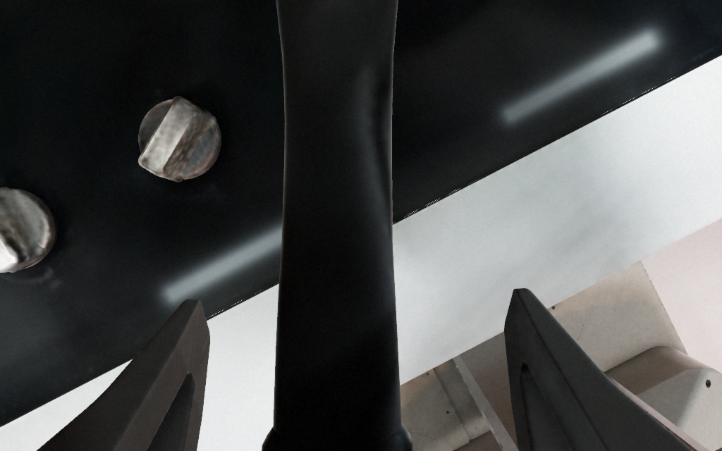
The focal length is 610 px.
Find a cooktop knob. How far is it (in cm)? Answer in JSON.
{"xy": [190, 134], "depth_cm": 28.2}
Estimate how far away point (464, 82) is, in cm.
30.9
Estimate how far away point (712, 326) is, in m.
1.147
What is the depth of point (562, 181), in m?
0.324
